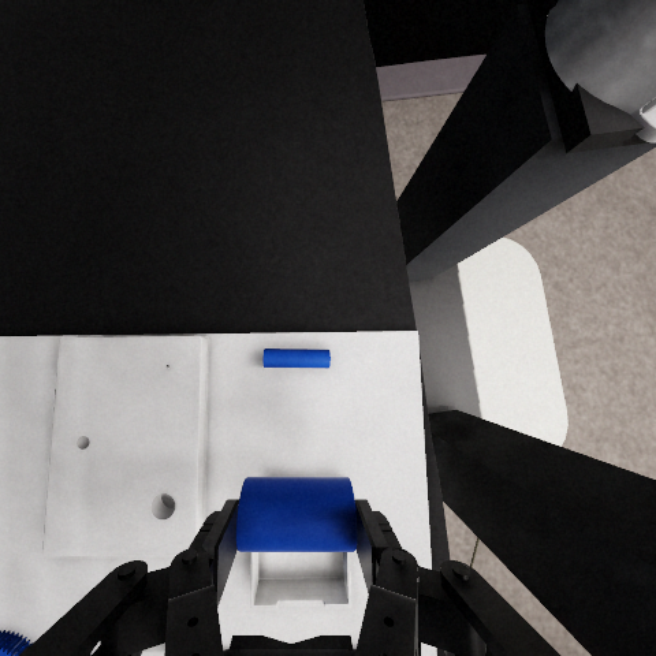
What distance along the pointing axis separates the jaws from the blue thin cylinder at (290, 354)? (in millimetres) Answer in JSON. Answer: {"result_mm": 52}
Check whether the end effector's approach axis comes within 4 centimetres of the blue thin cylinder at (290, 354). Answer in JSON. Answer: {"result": false}
